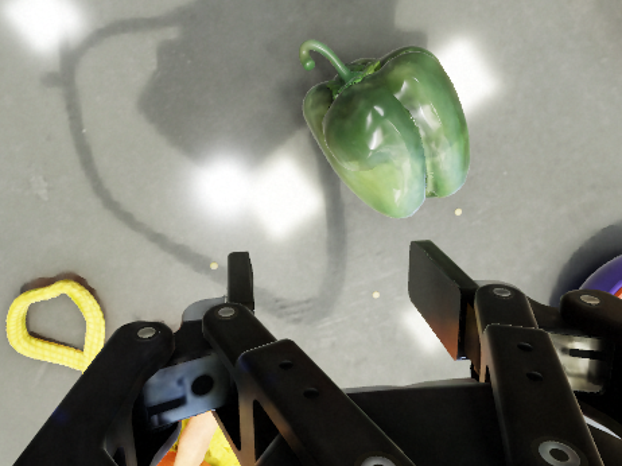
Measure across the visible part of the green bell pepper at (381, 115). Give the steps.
True size ~ 7.5 cm
Opposite edges: (320, 148), (450, 79)
Size in the image = sqrt((450 - 320)**2 + (148 - 79)**2) = 147 px
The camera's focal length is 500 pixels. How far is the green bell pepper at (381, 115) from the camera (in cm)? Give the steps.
Distance from the camera = focal length * true size / size in the image = 500 * 7.5 / 147 = 25.5 cm
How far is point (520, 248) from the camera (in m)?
0.345
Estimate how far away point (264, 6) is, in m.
0.300
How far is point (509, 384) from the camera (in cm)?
8.4
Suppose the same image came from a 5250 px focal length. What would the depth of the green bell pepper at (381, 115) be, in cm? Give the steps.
Distance from the camera = focal length * true size / size in the image = 5250 * 7.5 / 147 = 267.9 cm
